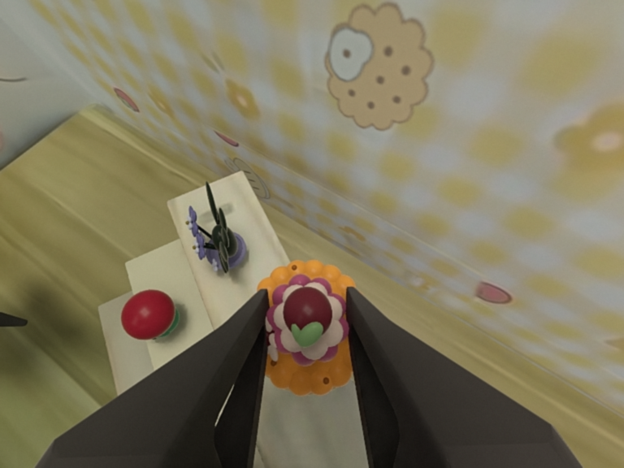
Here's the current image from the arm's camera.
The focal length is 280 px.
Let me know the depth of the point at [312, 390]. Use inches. approximately 4.4 in
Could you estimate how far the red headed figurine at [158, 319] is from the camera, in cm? approximately 19.4 cm
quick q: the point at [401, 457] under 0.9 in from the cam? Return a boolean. false
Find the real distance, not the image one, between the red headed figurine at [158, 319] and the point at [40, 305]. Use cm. approximately 28.0 cm
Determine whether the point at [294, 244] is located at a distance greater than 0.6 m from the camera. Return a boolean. false
